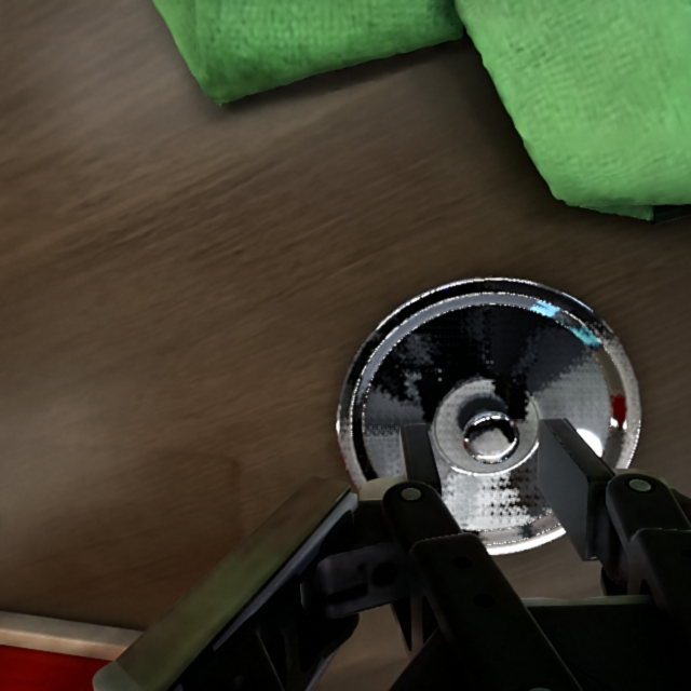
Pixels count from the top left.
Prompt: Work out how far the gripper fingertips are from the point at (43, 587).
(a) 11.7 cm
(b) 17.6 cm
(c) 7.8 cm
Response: b

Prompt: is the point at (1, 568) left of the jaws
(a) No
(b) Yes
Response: b

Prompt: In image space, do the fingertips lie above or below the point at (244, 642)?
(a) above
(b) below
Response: a

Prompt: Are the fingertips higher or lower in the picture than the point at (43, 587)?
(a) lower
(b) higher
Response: b

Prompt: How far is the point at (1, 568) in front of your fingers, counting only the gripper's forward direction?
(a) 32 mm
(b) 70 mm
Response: a

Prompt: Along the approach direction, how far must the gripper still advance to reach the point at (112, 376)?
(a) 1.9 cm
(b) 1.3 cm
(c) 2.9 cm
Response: c

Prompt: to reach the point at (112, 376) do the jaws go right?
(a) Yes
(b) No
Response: b

